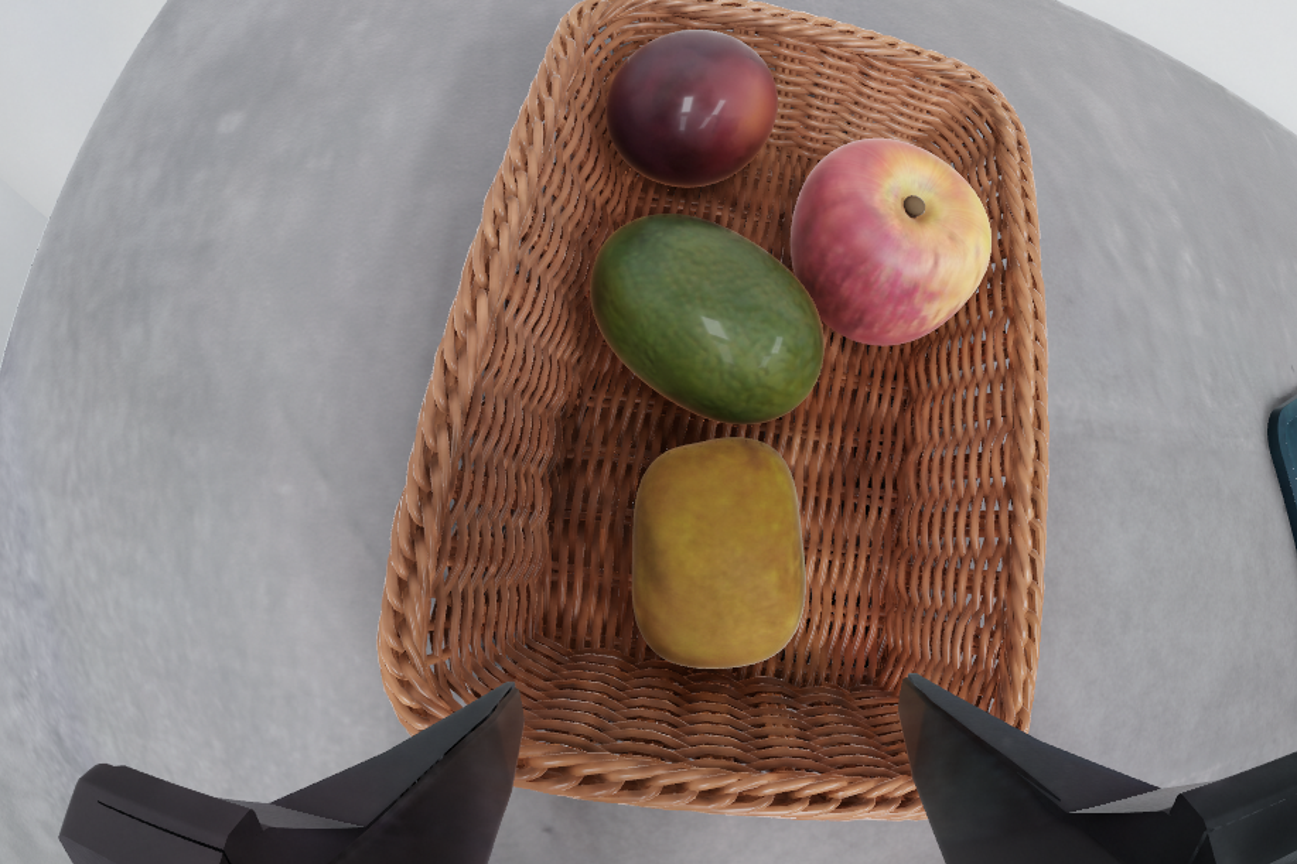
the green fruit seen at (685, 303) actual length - 8 centimeters.
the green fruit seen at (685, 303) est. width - 6 centimeters.
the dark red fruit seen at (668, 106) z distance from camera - 20 centimeters.
